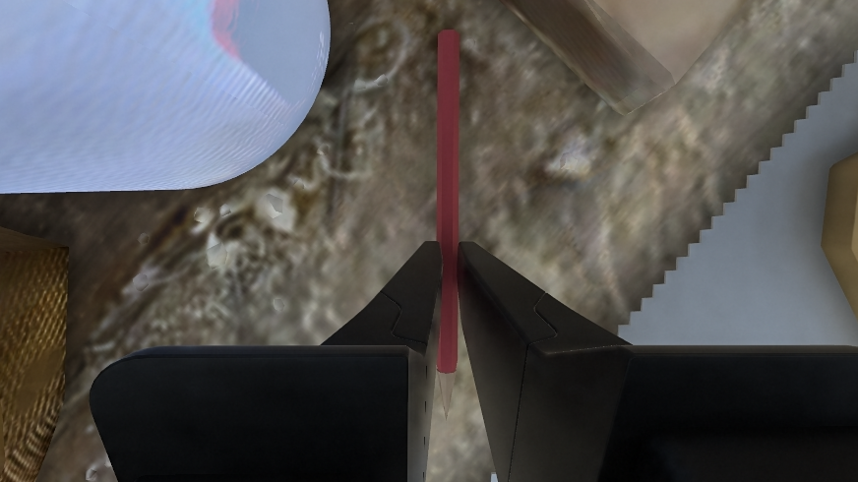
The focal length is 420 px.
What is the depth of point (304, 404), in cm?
3.8
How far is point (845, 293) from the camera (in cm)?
10.7
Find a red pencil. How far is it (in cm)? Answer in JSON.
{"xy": [445, 357], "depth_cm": 11.0}
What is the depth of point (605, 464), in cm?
4.3
